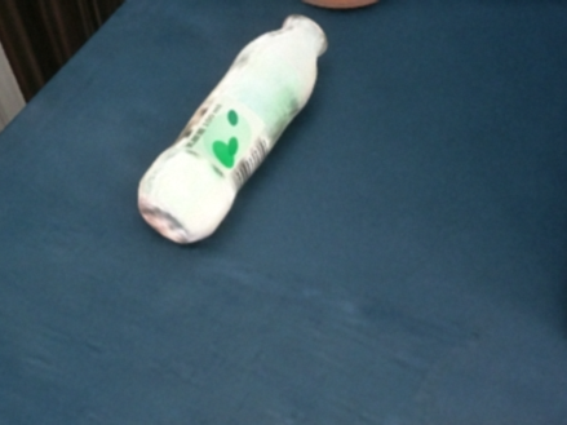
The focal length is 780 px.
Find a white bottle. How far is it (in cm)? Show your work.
Location: (274, 76)
Endpoints: (203, 102), (268, 151)
Span in pixels = sqrt((268 - 203)^2 + (151 - 102)^2) = 81 px
Actual span: about 3.5 cm
Depth = focal length * actual span / span in pixels = 780 * 3.5 / 81 = 33.7 cm
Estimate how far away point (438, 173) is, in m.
0.352
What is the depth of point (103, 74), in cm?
37.4
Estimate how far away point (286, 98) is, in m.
0.334
